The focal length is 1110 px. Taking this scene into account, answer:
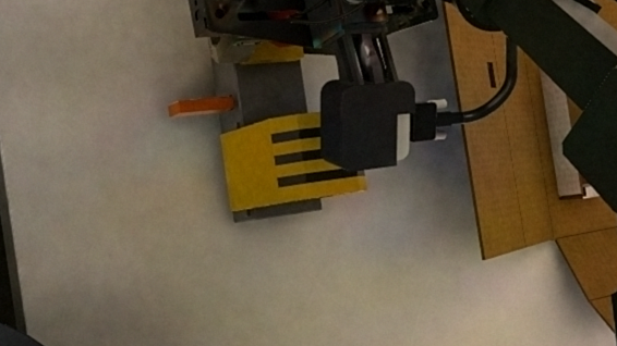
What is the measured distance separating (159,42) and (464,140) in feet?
0.695

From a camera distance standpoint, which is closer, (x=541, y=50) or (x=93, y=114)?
(x=541, y=50)

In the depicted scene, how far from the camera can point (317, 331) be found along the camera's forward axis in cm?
75.4

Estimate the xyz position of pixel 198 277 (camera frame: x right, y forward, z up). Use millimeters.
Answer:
(-70, 720, -67)

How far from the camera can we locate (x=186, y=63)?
730 millimetres

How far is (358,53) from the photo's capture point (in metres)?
0.606

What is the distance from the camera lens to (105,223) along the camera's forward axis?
2.282 ft

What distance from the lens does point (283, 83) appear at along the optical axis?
0.719 metres

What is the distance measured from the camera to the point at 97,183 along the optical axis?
696 millimetres

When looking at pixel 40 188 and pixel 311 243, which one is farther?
pixel 311 243

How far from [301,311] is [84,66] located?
0.215 metres

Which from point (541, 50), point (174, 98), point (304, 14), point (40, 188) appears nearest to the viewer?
point (541, 50)

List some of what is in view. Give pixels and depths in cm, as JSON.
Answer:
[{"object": "orange bar", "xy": [179, 106], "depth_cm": 69.1}]

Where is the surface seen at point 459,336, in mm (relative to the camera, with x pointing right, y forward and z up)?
(109, 805, -119)

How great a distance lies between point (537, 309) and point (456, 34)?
0.752ft

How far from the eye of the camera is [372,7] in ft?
1.971

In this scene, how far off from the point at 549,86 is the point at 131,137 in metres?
0.332

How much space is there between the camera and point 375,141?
59.9 centimetres
